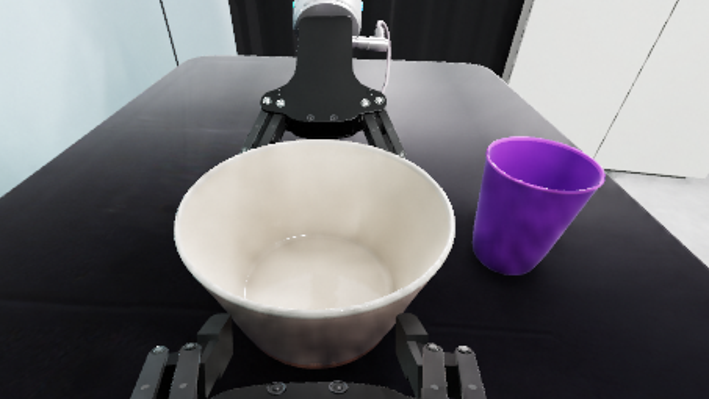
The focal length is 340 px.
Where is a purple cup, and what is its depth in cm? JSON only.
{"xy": [526, 210], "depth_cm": 19.5}
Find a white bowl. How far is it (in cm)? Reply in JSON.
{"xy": [298, 258], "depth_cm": 22.1}
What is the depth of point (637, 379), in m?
0.18
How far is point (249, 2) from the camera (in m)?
1.48
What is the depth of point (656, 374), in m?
0.18
